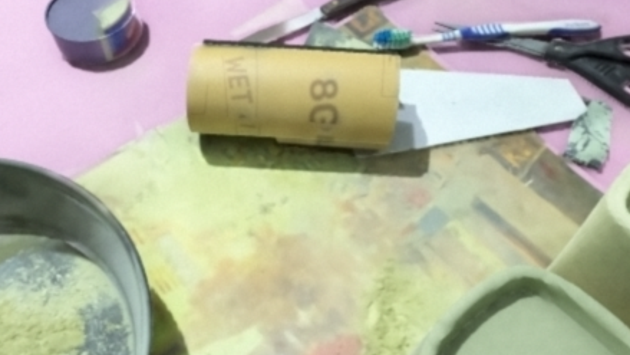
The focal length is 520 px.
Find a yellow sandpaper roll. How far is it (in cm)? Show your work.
Position in the image: (327, 105)
Edges: (186, 85), (398, 97)
Apparent size = √((398 - 186)² + (97 - 85)²) = 212 px
Real size ≈ 13.0 cm
Depth = focal length · real size / apparent size = 520 · 13.0 / 212 = 31.9 cm
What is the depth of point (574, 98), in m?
0.378
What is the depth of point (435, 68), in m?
0.398
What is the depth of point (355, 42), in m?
0.409
